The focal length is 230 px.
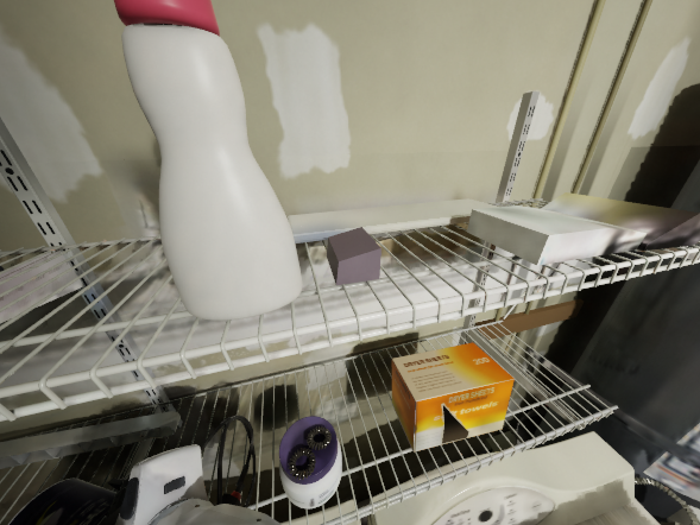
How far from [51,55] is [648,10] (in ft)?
3.30

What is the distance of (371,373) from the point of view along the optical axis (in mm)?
731

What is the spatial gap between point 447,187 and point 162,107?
0.52 m

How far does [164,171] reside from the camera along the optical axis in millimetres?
153

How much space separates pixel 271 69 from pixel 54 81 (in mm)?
272

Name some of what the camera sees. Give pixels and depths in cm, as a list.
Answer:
- flat white box (560, 232): 24.9 cm
- orange box (424, 405): 37.4 cm
- purplish-grey box (347, 261): 22.4 cm

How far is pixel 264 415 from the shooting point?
676 millimetres

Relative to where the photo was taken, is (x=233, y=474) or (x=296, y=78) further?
(x=233, y=474)

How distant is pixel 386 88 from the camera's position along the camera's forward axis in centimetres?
41.5

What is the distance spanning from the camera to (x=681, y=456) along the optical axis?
1.913ft

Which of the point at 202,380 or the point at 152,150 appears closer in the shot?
the point at 152,150

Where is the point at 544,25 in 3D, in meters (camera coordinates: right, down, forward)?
(0.364, -0.441, 0.443)

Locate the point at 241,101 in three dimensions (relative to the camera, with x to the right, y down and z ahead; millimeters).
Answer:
(-69, -102, 152)

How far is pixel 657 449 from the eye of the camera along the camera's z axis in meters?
0.62

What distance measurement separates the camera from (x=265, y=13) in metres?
0.34

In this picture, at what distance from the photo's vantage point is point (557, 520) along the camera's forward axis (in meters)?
0.53

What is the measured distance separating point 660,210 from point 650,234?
0.05 meters

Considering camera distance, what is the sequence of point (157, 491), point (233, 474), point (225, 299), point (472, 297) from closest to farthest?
1. point (225, 299)
2. point (472, 297)
3. point (157, 491)
4. point (233, 474)
